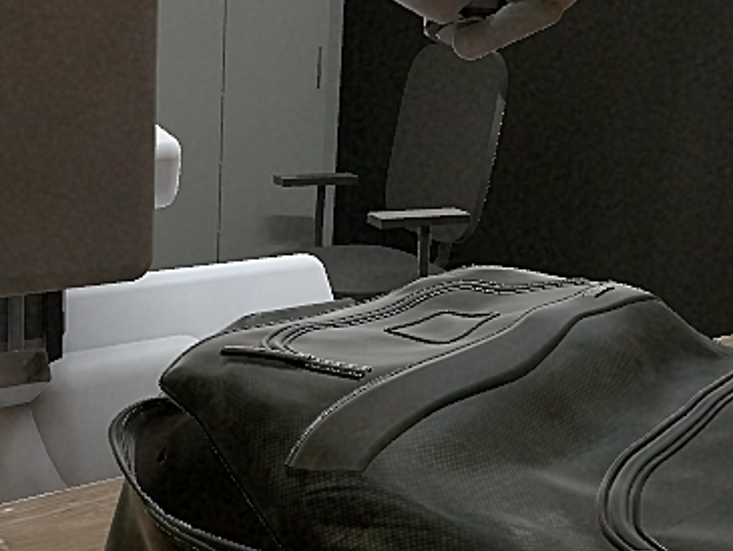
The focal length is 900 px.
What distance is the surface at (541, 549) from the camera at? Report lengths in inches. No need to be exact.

About 11 inches.

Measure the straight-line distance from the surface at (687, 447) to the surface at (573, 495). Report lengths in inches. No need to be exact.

About 3 inches.

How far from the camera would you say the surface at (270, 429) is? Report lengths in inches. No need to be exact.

About 13 inches.

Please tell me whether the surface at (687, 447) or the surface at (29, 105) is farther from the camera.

The surface at (29, 105).

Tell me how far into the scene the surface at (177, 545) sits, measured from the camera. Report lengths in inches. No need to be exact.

About 12 inches.

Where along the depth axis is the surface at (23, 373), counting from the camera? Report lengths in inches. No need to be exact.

About 29 inches.

